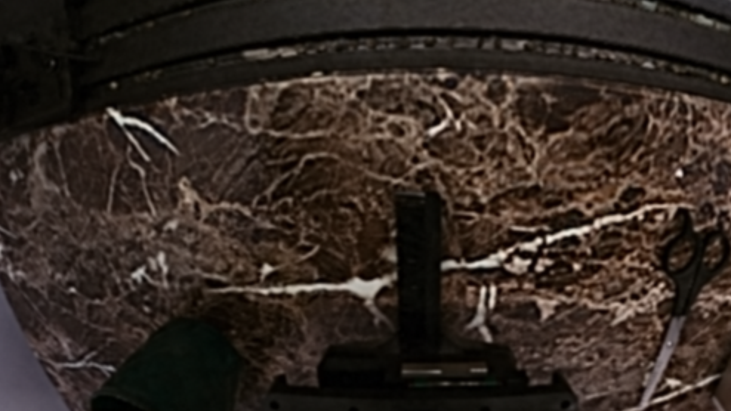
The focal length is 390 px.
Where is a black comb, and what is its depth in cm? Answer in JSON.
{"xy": [415, 221], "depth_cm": 17.9}
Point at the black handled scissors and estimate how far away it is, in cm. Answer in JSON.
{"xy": [687, 294], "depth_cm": 20.6}
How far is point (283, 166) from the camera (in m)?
0.184
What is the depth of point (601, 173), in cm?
18.0
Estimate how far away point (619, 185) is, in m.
0.182
